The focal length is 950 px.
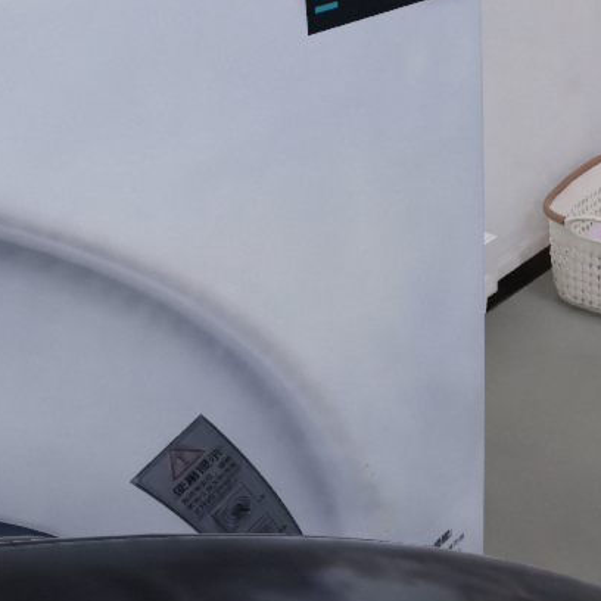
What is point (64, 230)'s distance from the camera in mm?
198

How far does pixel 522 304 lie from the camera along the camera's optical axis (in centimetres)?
142.7

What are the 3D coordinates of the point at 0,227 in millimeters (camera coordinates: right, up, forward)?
(-61, 15, 193)

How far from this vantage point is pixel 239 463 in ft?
0.95

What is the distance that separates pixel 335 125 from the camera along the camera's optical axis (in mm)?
246

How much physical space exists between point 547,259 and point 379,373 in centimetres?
126.0

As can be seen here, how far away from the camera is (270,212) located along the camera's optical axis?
238 mm

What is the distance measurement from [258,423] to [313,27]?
121mm

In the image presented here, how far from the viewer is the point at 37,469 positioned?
0.24 meters

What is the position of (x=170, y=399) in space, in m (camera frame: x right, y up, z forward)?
(-0.036, -0.027, 0.261)

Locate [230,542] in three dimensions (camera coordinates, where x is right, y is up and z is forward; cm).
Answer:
(-0.7, -2.3, 9.1)

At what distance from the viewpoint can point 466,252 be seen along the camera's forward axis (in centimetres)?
31.0

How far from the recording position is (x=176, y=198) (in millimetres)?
216

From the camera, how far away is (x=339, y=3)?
23.7cm

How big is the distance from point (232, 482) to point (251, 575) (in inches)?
8.12

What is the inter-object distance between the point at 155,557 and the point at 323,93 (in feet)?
0.57
